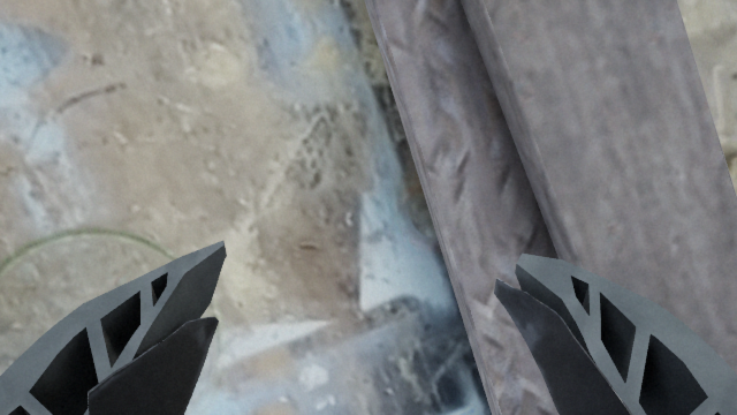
fingertips to the spot at [90, 249] along approach axis: 77 mm
TCP approach offset of the spot at [15, 183]: 88 mm
the spot at [407, 69] left or right of hand: right
